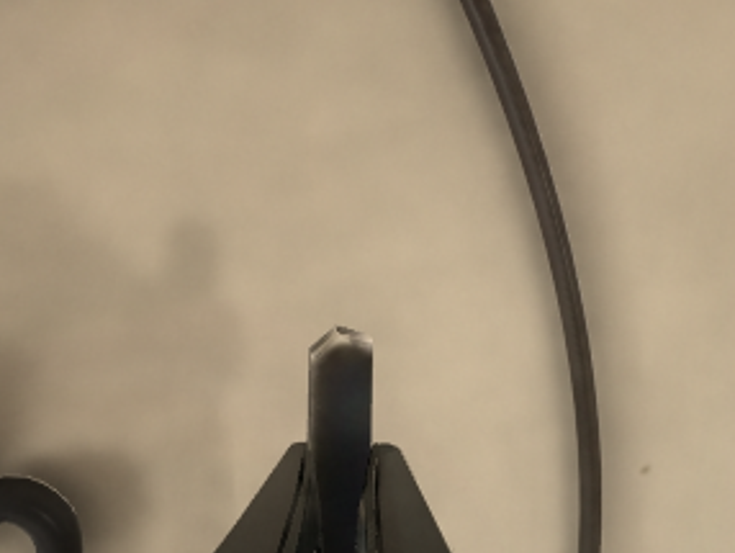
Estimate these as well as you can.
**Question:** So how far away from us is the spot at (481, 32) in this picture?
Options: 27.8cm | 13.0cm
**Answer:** 13.0cm

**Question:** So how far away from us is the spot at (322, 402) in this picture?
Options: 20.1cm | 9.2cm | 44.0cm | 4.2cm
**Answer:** 9.2cm

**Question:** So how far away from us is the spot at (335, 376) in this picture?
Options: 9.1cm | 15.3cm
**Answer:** 9.1cm

